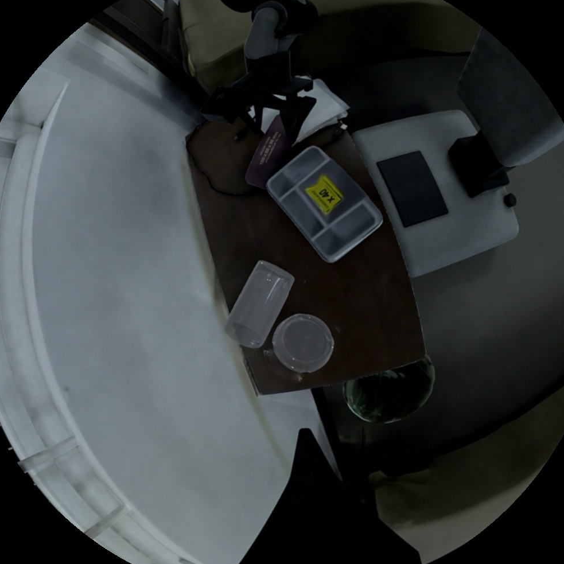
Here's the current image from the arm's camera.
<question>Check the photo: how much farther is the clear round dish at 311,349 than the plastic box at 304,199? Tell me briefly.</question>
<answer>Close to 3.6 inches.</answer>
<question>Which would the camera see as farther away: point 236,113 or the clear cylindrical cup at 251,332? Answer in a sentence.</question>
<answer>I think the clear cylindrical cup at 251,332.</answer>
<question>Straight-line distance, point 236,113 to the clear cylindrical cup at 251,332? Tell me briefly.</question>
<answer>Approximately 11.3 inches.</answer>
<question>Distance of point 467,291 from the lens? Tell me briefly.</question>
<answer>24.3 inches, roughly.</answer>
